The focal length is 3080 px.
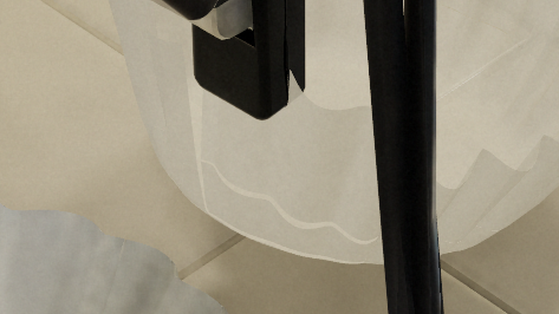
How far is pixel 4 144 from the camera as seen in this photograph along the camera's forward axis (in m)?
0.744

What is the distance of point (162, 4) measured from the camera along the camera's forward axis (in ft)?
1.975

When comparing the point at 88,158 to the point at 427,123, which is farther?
the point at 88,158

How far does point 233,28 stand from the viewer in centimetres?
62.7

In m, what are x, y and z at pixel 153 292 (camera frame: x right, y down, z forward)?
(-0.026, 0.028, 0.637)

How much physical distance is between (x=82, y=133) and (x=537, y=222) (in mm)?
113

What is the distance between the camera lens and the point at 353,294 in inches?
27.73

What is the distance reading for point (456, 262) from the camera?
2.337 ft

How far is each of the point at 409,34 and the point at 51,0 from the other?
1.203ft

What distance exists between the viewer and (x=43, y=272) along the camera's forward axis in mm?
645

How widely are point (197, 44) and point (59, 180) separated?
0.315 feet

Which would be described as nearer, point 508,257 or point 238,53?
point 238,53

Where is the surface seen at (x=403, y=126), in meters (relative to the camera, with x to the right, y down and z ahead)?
(0.017, -0.004, 0.423)

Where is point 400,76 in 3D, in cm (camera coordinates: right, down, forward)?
(1.7, -1.1, 42.5)

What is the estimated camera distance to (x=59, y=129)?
748 millimetres

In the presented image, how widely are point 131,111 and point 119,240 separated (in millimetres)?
121

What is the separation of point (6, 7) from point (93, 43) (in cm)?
2.7

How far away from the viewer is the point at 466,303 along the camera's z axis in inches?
27.63

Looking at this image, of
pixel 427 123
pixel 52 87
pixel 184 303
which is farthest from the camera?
pixel 52 87

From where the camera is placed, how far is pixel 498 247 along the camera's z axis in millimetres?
716

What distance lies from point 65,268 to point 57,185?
9.0 cm

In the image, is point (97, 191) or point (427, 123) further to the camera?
point (97, 191)

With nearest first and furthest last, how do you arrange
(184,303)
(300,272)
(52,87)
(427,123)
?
1. (427,123)
2. (184,303)
3. (300,272)
4. (52,87)
